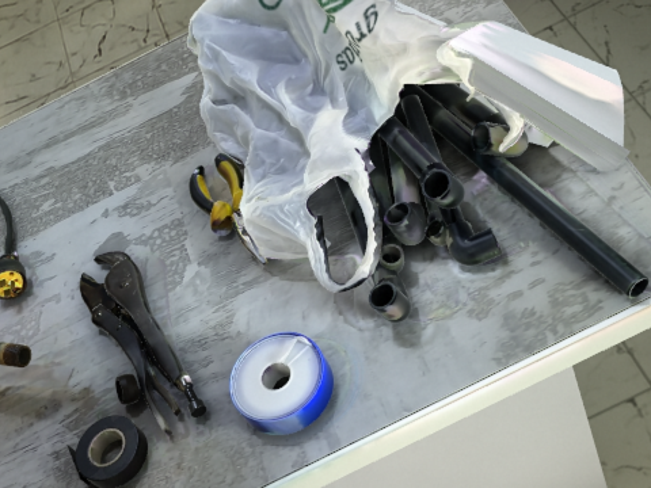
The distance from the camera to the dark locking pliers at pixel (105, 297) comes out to 99.1 cm.
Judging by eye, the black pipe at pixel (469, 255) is 87.1 cm from the camera.
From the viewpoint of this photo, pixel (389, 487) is 145.0 cm away.
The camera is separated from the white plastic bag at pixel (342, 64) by 98.0 cm.
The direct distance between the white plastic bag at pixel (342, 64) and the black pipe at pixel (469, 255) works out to 23.7 cm.
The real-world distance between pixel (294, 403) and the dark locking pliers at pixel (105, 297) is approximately 25.6 cm.
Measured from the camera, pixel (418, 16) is 90.2 cm away.
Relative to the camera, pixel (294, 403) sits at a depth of 83.7 cm.
